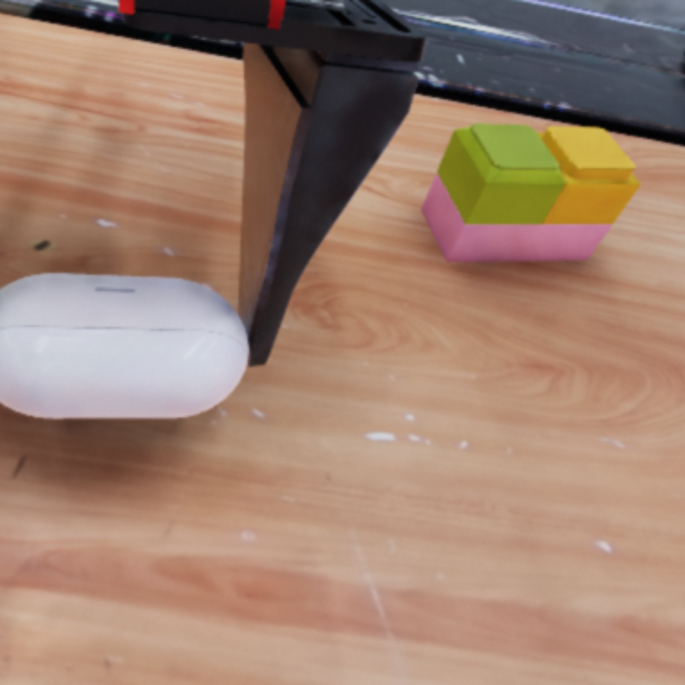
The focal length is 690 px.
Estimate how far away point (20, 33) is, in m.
0.328
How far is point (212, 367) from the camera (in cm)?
16.4
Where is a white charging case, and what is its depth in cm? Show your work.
Location: (192, 329)
Edge pixels: (108, 275), (108, 417)
Apparent size = 417 - 275 = 142 px
Actual size ≈ 3.7 cm
Depth = focal length × actual size / apparent size = 690 × 3.7 / 142 = 18.0 cm
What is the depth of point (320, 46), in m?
0.134
